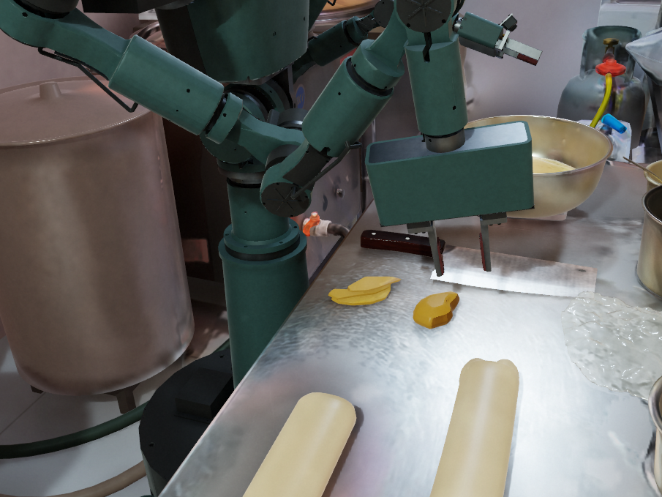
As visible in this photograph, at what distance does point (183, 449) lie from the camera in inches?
54.56

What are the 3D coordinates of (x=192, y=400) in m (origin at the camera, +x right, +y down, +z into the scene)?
(-0.286, 0.313, 1.453)

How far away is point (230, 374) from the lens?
1522mm

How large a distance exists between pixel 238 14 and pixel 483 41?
0.546m

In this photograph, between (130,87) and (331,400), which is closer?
(331,400)

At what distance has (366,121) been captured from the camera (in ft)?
2.311

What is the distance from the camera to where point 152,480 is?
4.514 ft

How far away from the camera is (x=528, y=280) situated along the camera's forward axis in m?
0.850

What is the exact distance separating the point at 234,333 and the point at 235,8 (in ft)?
1.966

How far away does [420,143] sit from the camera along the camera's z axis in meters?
0.684

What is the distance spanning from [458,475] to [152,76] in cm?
50.7

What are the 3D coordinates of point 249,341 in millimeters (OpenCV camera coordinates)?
(-147, 168, 1274)

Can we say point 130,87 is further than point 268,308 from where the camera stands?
No

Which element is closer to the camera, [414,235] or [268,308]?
[414,235]

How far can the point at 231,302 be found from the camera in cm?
126.3

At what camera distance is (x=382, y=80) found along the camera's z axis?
666mm

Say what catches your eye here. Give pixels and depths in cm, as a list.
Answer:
- long cream dough roll (478,417): 60.4 cm
- short cream dough roll (322,438): 59.4 cm
- yellow slice (369,285): 84.5 cm

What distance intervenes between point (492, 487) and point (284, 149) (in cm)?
44.4
